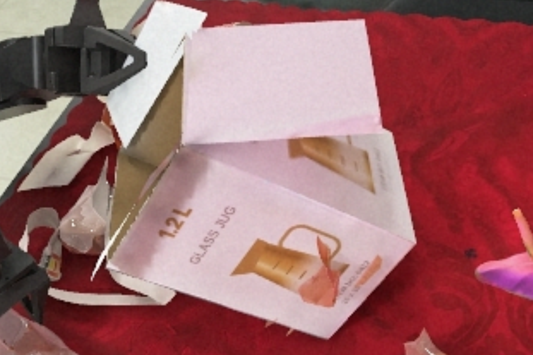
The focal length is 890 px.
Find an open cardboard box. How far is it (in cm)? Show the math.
Location: (312, 143)
Endpoints: (248, 313), (275, 24)
Apparent size = sqrt((275 - 248)^2 + (313 - 24)^2) = 290 px
Real size: about 27.7 cm
Depth = focal length * real size / apparent size = 890 * 27.7 / 290 = 85.0 cm
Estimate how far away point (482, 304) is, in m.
0.949
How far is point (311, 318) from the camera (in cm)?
90.3
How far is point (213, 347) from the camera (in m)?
0.942
